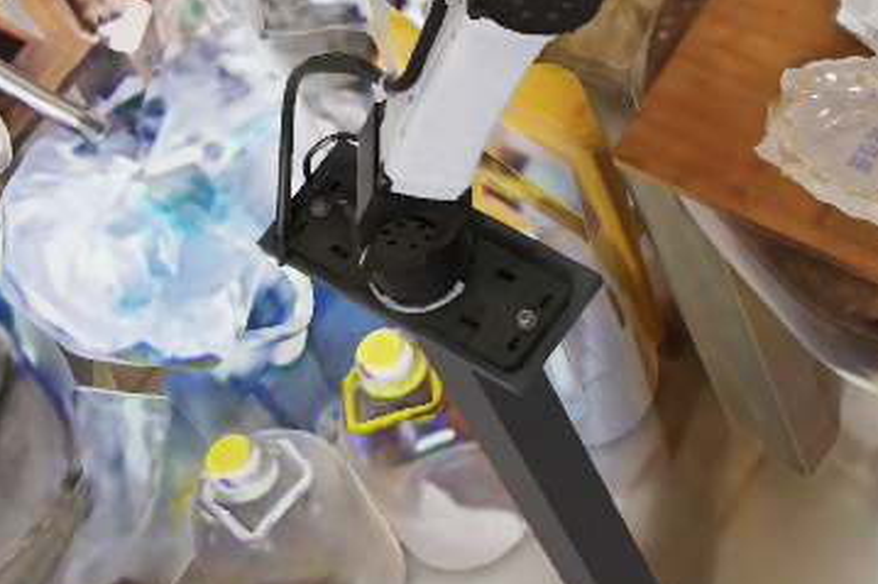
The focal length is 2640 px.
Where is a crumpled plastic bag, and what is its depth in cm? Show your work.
Location: (121, 292)
Opposite edges: (19, 163), (219, 363)
Apparent size = √((219 - 19)² + (363 - 163)²) = 283 px
True size ≈ 24.7 cm
Distance from the camera = focal length × true size / apparent size = 2640 × 24.7 / 283 = 230.4 cm
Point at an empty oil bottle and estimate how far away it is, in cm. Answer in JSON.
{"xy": [284, 529], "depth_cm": 233.8}
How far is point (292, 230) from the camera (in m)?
1.762
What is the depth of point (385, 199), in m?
1.592
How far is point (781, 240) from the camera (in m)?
1.727
